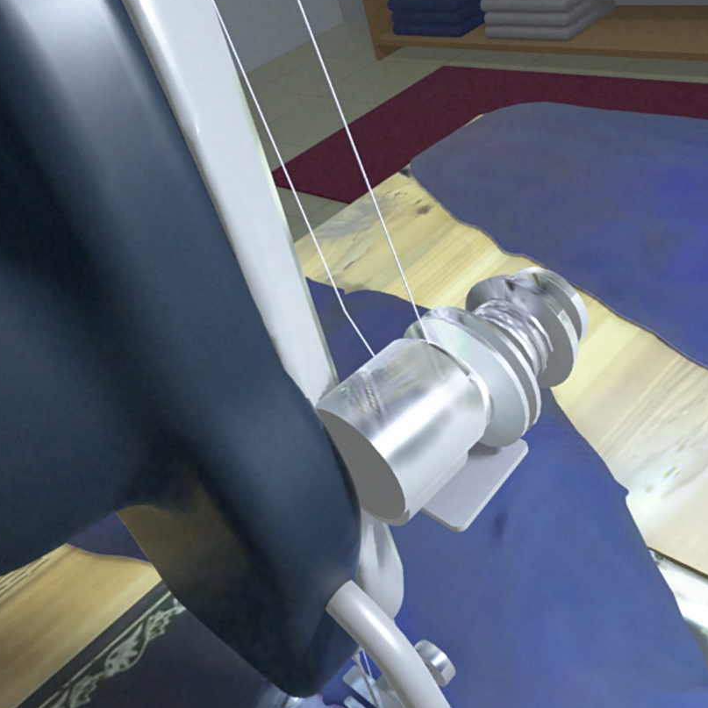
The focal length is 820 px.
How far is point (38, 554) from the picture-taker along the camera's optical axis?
10.4 cm

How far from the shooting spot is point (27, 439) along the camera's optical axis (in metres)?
0.09

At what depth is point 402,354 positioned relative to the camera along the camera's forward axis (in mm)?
113

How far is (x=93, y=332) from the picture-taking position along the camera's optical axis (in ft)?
0.29

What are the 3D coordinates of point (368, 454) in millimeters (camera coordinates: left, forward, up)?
(-2, 106, -13)

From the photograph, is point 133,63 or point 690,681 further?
point 690,681

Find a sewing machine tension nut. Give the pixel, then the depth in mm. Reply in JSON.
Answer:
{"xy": [542, 301], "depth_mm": 129}

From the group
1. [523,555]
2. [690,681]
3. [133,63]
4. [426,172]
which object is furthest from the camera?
[426,172]

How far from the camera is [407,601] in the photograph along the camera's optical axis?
22.9 cm

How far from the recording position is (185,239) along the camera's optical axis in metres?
0.09

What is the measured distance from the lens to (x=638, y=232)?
12.94 inches

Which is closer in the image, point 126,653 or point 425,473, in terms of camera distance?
point 425,473

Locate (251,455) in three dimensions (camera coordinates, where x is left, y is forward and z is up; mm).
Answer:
(12, 100, -12)

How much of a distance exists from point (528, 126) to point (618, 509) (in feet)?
0.94

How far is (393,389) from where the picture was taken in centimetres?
10.8

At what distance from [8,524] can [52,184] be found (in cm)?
4.0

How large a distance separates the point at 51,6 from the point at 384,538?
0.337 ft
